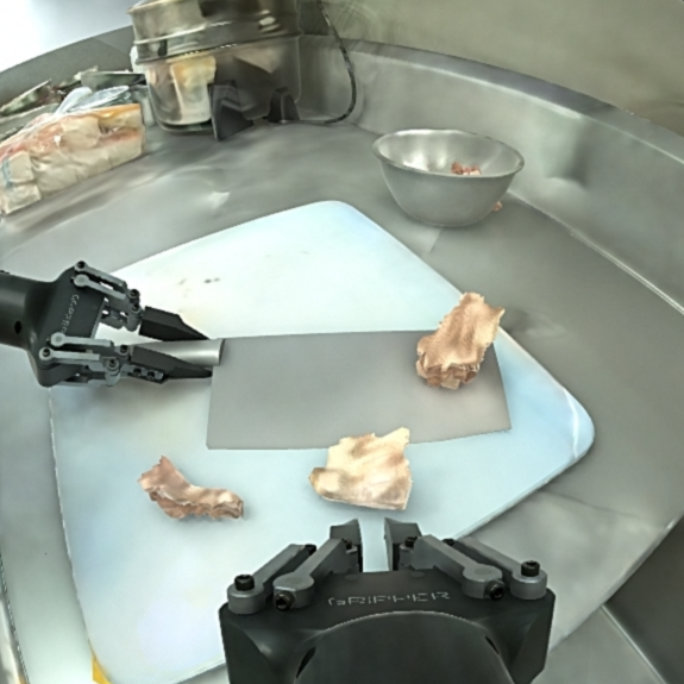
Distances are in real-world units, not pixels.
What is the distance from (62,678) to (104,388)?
0.707ft

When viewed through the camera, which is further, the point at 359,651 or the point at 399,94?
the point at 399,94

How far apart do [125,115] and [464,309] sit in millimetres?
742

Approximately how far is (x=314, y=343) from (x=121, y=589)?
0.207 meters

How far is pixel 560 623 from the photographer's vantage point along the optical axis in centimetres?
20.5

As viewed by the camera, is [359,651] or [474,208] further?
[474,208]

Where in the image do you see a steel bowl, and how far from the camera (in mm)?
[430, 181], 452 mm

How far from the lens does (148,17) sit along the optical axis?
2.189 feet

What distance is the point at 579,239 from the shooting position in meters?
0.507

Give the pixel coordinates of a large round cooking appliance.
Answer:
[180,49]

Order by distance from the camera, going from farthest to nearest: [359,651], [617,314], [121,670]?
1. [617,314]
2. [121,670]
3. [359,651]

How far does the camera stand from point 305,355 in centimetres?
32.9

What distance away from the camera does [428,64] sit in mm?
609

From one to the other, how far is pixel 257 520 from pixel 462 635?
196mm

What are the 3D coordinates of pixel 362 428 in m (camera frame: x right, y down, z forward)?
(0.013, 0.055, 0.295)

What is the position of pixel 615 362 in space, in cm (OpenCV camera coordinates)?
(23.3, 0.9, 35.5)

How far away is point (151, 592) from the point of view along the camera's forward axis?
21.7 centimetres

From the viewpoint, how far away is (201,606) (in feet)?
0.697

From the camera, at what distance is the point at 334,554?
0.137 m
